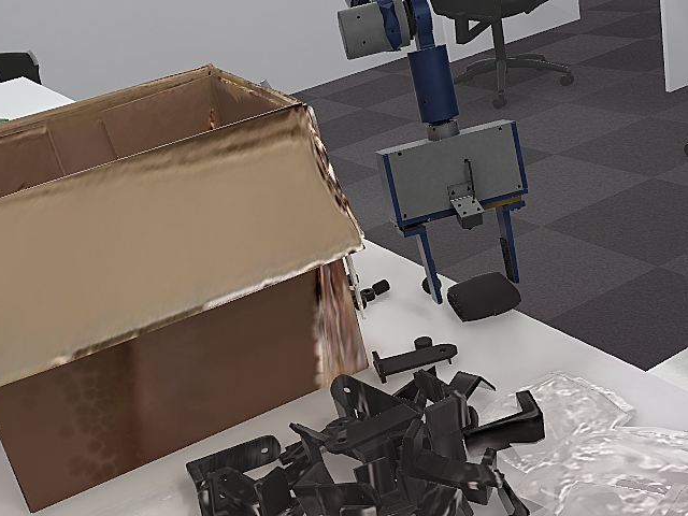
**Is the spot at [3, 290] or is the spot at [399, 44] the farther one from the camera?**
spot at [399, 44]

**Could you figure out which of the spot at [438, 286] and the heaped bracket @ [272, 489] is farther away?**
spot at [438, 286]

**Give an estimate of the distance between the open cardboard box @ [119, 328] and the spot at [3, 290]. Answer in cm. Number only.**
10.1

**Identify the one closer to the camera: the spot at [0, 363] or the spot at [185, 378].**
spot at [0, 363]

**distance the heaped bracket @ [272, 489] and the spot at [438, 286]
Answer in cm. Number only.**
35.8

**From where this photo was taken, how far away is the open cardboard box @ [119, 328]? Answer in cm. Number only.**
80.8

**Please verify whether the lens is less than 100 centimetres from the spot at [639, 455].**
Yes.

